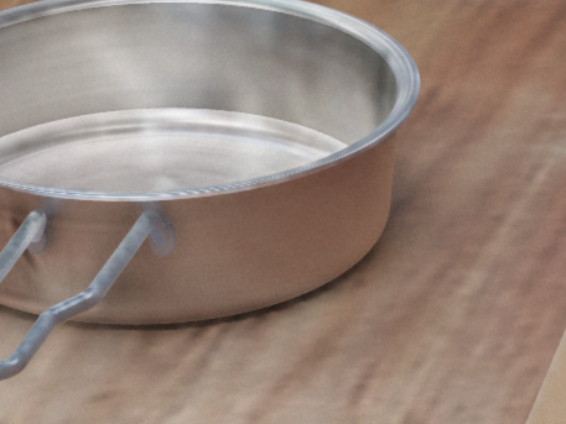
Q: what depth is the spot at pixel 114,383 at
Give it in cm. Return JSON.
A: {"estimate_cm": 52.4}
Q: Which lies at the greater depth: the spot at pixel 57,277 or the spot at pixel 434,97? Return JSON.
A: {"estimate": "spot at pixel 434,97"}
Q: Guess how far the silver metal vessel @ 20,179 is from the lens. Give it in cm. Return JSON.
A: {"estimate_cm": 59.9}
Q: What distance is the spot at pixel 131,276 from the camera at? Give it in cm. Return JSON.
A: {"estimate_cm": 53.5}
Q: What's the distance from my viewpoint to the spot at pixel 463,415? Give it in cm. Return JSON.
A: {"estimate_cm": 51.1}
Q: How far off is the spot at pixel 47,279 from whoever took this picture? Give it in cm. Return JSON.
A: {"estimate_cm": 53.9}
